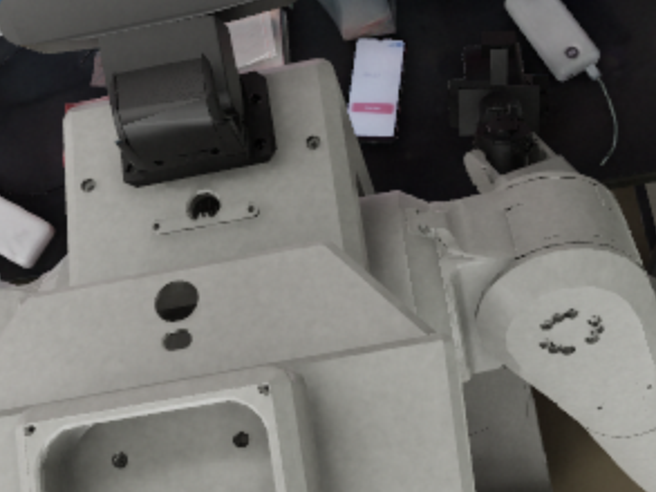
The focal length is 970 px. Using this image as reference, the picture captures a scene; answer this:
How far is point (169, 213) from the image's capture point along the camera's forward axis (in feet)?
2.007

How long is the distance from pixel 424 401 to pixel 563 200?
0.784ft

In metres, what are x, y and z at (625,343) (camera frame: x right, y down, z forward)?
(0.202, 0.066, 0.651)

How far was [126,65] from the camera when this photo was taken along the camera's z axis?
56.4cm

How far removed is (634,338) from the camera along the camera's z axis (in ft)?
2.127

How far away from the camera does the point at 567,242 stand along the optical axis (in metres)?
0.619

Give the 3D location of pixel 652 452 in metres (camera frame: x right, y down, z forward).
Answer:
(0.250, 0.159, 0.741)

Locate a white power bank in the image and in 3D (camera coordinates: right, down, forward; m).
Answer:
(3, 218), at (-0.449, -0.039, 1.372)

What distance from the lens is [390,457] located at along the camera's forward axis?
46.4cm

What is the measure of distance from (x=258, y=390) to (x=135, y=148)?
0.671ft

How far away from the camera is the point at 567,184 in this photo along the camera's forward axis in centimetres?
66.2

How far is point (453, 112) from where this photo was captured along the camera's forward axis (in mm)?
1265

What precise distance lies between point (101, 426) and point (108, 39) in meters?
0.224

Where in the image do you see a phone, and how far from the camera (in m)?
(383, 99), 1.358 m

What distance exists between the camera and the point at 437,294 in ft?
2.053
